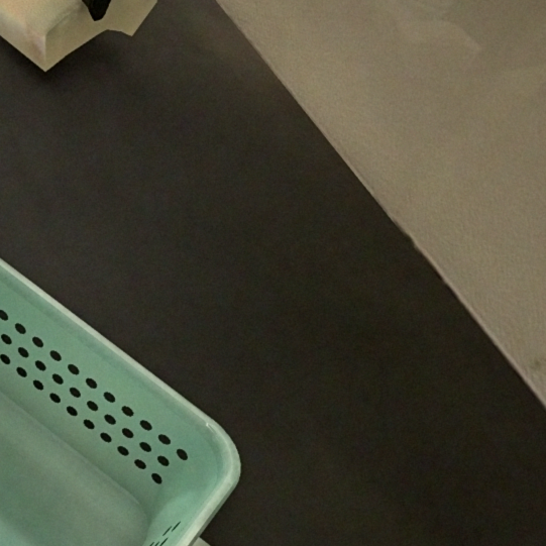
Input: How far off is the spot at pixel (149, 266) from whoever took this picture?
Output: It's roughly 490 mm from the lens.
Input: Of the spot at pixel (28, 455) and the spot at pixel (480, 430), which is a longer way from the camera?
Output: My answer is the spot at pixel (480, 430).
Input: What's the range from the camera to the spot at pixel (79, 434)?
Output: Its depth is about 357 mm.
